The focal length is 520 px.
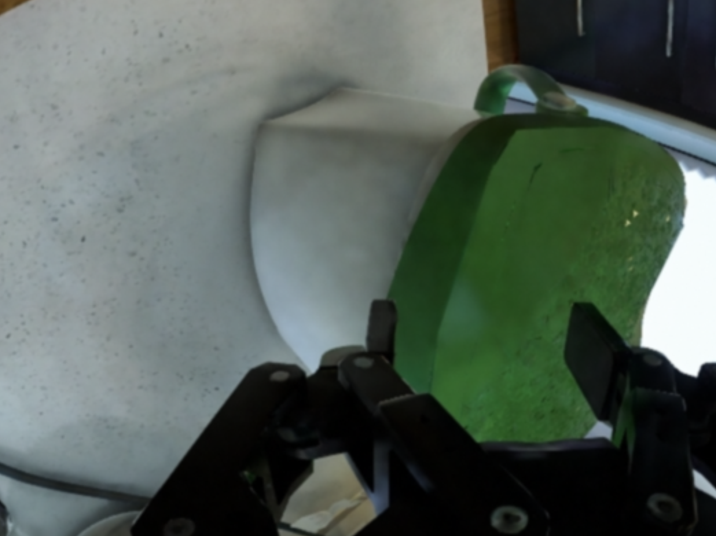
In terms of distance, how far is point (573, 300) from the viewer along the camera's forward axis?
0.711ft

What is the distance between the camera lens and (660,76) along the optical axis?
1.295 metres

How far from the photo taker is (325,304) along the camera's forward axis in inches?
11.29

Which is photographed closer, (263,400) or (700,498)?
(700,498)

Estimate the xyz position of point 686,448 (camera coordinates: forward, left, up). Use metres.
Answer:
(0.075, -0.058, -0.031)

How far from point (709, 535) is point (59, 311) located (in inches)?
13.83

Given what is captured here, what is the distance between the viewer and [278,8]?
1.037ft

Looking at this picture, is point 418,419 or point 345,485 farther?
point 345,485

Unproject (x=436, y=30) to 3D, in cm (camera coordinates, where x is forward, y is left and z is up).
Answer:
(40.4, -6.2, 20.1)

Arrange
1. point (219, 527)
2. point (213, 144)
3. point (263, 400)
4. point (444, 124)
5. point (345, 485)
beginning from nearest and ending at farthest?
point (219, 527), point (263, 400), point (444, 124), point (213, 144), point (345, 485)

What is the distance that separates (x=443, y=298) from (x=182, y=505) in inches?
5.19

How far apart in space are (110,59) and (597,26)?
1.550 meters

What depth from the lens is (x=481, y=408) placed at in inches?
8.70

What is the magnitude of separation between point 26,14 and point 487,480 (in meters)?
0.306

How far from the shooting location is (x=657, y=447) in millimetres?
75

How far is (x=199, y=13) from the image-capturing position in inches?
11.27

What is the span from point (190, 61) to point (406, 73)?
0.182 metres

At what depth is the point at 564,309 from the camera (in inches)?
8.47

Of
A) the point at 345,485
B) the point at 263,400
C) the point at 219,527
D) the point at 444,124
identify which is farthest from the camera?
the point at 345,485

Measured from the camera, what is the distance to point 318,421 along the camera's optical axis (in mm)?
112

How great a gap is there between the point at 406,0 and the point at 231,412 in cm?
37.0

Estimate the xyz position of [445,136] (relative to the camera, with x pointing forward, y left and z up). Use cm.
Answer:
(21.5, -3.7, 5.7)

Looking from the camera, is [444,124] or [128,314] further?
[128,314]
